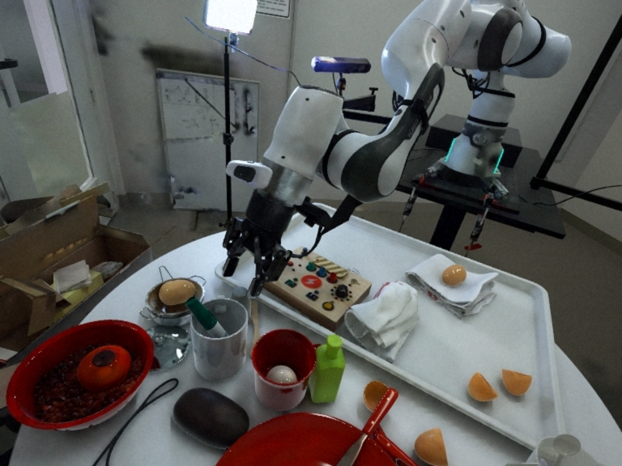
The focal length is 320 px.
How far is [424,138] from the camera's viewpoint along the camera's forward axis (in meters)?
1.544

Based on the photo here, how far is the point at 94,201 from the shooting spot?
0.924 meters

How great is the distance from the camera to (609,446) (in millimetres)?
487

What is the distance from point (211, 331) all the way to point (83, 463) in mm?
203

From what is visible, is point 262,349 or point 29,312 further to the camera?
point 29,312

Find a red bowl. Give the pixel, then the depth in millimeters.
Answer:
(39,361), 439 millimeters

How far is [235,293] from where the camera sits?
56.1 cm

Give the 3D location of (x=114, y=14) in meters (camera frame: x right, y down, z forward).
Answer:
(-1.061, -1.179, 1.731)

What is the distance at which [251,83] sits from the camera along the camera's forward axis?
1.990 m

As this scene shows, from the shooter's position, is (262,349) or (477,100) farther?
(477,100)

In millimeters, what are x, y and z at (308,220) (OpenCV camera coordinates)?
(-4, -22, 564)

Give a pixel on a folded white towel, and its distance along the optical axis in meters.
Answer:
(426,271), 0.749 meters

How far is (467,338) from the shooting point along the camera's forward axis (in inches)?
24.84

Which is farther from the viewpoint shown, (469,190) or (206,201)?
(206,201)

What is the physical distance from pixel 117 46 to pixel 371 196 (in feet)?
6.664

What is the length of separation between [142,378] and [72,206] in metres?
0.652

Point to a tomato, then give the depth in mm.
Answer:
(111, 366), 433 mm

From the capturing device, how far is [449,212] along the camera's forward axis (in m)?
1.018

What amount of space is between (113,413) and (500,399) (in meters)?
0.578

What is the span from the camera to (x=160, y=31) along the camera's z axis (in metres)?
1.805

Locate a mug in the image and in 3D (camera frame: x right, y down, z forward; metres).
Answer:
(285,353), at (-0.041, 0.194, 0.516)
